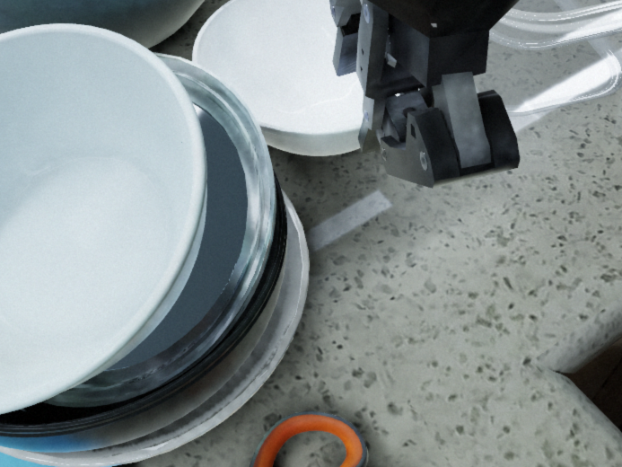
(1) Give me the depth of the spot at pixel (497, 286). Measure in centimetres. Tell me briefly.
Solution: 34.1 centimeters or so.
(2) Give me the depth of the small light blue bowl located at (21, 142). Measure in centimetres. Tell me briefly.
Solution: 30.2 centimeters or so.
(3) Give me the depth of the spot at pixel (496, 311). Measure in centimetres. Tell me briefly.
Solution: 33.4 centimeters or so.
